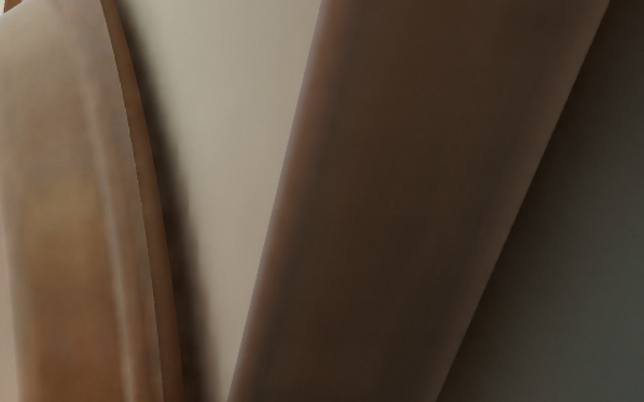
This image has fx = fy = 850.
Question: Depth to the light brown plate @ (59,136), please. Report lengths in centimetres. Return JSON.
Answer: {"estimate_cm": 14.1}

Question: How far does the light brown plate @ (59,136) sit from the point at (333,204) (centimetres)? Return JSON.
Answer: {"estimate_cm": 7.0}

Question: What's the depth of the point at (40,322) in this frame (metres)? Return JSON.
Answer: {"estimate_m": 0.128}

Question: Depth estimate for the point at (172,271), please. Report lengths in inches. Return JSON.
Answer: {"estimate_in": 4.9}

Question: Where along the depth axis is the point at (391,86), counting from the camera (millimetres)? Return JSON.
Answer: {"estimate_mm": 83}

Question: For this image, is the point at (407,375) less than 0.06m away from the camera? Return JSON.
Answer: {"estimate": false}

